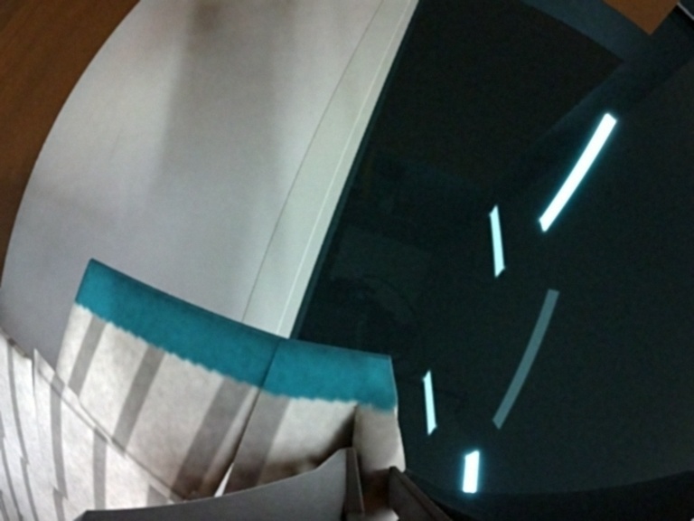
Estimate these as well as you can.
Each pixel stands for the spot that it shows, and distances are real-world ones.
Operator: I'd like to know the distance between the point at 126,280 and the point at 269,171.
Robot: Approx. 6.0 inches
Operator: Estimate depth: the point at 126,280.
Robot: Approx. 3.2 inches
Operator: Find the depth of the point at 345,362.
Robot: Approx. 3.1 inches
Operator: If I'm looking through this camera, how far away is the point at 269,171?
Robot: Approx. 8.4 inches
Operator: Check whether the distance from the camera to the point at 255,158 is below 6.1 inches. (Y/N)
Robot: N
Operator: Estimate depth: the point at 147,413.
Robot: Approx. 2.8 inches
